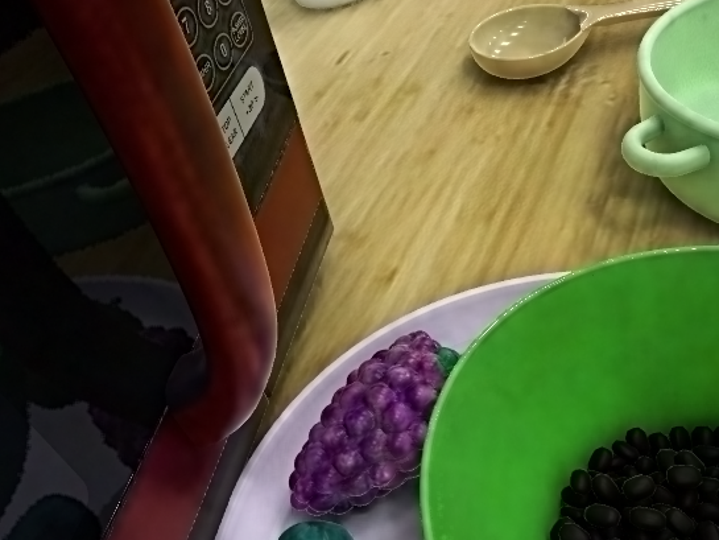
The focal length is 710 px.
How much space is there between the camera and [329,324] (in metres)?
0.317

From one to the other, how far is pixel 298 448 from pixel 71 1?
183mm

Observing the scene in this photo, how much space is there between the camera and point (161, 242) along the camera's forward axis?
0.146 meters

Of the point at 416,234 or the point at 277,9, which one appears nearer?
the point at 416,234

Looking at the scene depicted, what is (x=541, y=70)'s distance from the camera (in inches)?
16.59

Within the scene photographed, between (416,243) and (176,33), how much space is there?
22.4cm

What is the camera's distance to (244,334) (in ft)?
0.542

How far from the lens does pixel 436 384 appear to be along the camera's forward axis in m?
0.233

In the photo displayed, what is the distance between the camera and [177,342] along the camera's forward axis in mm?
203

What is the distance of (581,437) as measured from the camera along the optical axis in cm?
23.2

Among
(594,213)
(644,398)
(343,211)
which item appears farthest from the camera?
(343,211)

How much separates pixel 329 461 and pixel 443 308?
83mm

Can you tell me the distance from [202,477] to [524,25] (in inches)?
14.26

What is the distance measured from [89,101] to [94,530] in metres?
0.103

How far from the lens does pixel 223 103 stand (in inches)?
9.14

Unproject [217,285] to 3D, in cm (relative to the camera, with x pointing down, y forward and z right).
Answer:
(0.4, 15.3, -3.1)

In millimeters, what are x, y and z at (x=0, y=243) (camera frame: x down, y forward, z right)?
(-5, 144, -73)

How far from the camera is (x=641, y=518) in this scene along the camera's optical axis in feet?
0.661

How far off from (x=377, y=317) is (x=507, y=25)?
0.244 meters

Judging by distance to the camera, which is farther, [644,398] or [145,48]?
[644,398]

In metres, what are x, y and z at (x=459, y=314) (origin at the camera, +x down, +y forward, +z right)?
(0.019, 0.285, 0.040)

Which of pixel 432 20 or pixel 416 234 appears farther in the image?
pixel 432 20

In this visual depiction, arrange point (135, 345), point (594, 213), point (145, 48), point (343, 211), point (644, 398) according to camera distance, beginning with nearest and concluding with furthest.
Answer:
point (145, 48)
point (135, 345)
point (644, 398)
point (594, 213)
point (343, 211)
